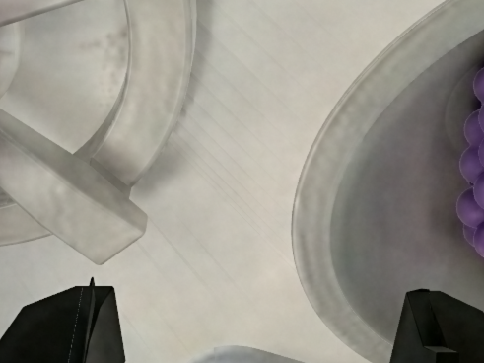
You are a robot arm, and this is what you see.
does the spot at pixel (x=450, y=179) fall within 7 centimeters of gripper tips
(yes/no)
no

